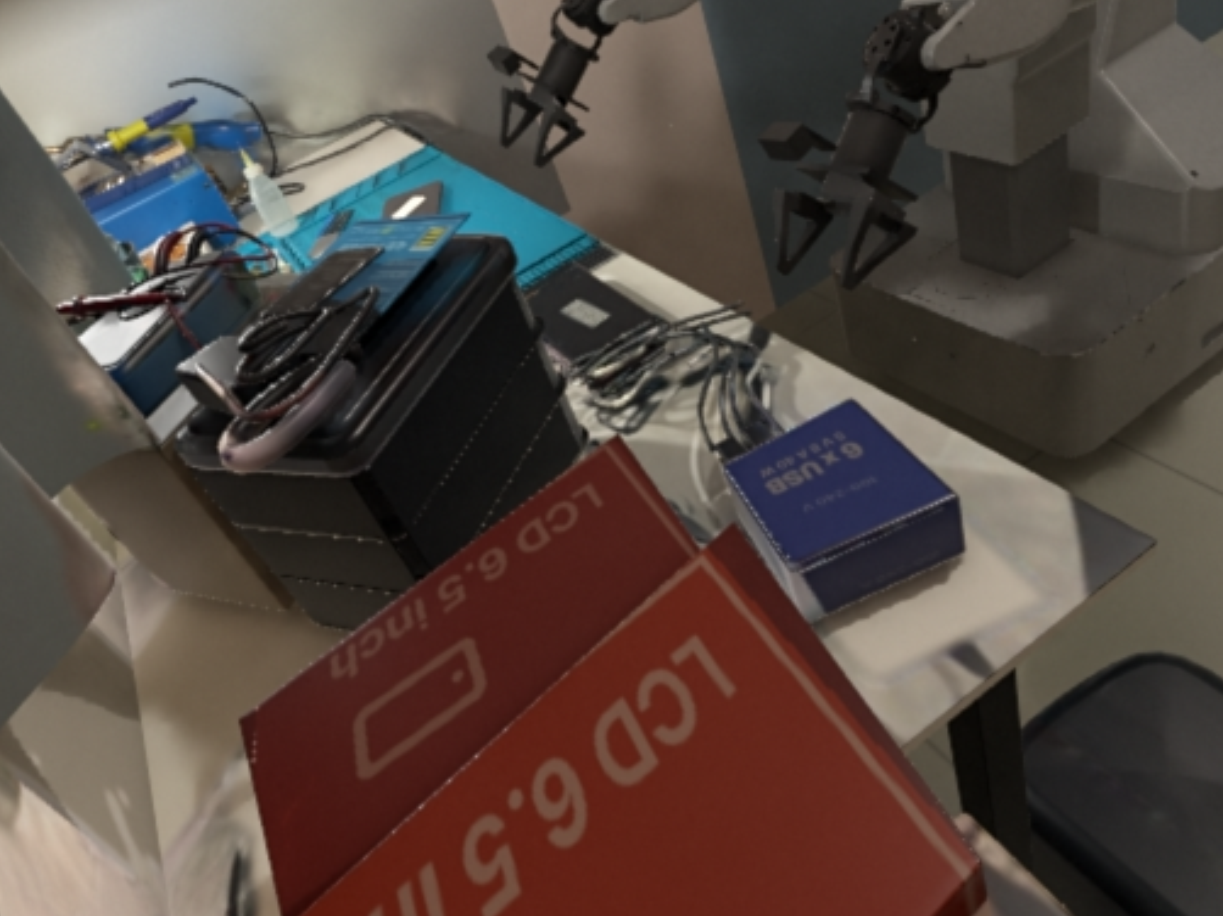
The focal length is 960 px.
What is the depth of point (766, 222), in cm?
191.7
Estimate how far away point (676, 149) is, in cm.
175.0
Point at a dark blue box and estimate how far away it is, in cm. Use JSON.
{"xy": [814, 522], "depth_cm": 50.6}
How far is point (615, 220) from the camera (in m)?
1.755
